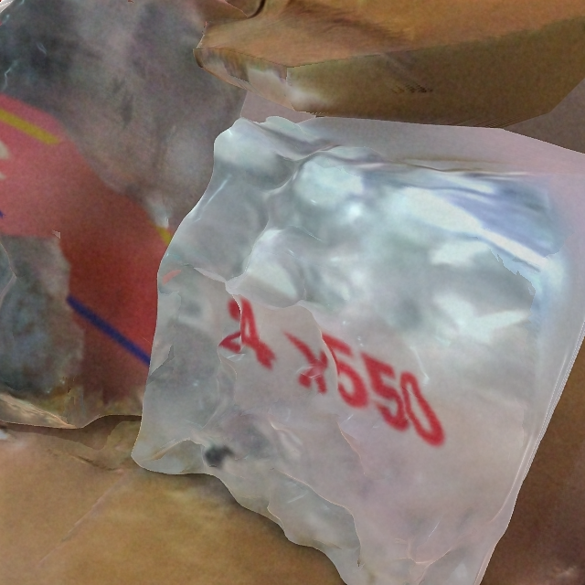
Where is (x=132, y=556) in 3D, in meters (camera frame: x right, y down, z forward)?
(-0.092, 0.153, 0.422)

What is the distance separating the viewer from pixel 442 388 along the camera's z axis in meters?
0.366

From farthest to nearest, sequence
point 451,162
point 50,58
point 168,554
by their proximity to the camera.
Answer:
1. point 451,162
2. point 168,554
3. point 50,58

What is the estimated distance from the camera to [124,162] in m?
0.440

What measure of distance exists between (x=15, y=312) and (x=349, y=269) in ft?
0.712

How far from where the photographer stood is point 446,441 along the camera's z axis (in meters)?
0.379

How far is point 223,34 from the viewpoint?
44.3 cm

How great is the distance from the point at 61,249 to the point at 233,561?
0.214 m

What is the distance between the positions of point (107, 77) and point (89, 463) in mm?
248

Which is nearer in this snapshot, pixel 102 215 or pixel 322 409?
pixel 322 409

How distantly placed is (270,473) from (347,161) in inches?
7.72

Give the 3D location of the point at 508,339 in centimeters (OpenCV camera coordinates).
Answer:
(11.2, 2.4, 37.9)

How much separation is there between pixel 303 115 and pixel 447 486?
11.87 inches

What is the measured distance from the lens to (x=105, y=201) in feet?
1.455

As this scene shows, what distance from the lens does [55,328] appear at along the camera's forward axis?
473 millimetres

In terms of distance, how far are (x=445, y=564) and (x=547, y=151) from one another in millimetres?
319

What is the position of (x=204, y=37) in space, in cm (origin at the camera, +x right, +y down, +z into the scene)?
(-5.4, -15.7, 44.8)

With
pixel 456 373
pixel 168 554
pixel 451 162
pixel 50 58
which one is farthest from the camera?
pixel 451 162

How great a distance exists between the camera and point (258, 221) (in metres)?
0.441

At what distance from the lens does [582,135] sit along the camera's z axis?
2.716 feet

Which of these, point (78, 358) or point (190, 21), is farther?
point (78, 358)

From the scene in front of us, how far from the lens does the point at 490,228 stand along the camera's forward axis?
1.311ft
